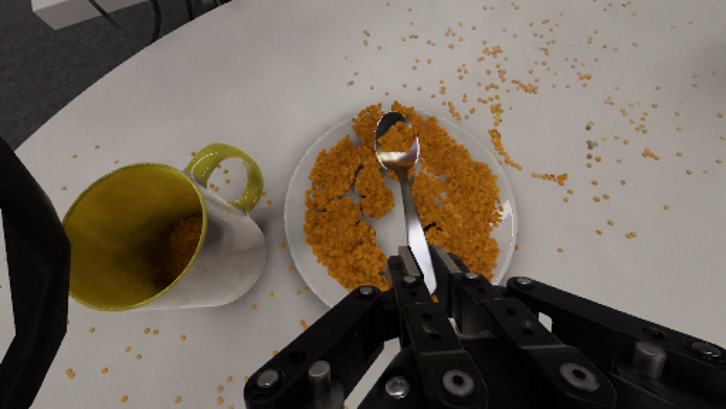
the mug @ <118, 233> offset from fingertips (inches; use signs: + is right and up and forward)	(-7.6, 0.2, 1.4)
the plate @ <297, 235> separation from fingertips (inches)	4.4
